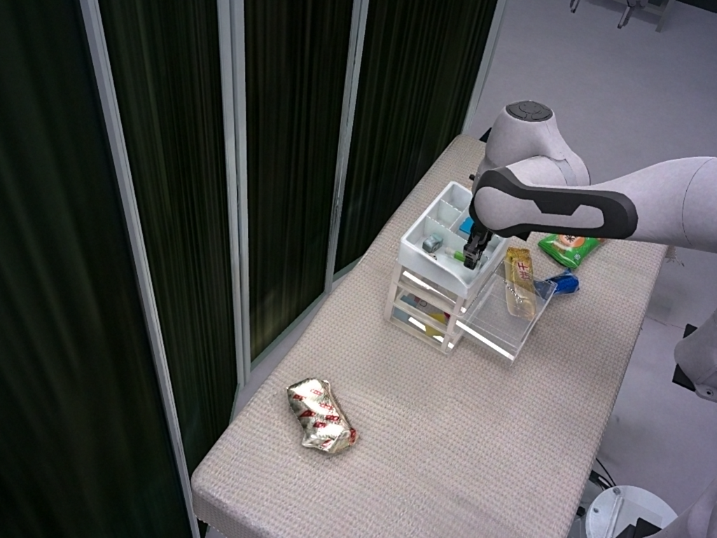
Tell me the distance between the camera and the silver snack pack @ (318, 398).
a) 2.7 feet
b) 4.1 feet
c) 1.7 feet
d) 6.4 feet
b)
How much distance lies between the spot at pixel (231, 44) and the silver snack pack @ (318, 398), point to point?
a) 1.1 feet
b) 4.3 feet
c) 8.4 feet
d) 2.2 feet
d)
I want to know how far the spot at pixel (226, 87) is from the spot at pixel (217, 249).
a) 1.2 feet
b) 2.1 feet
a)
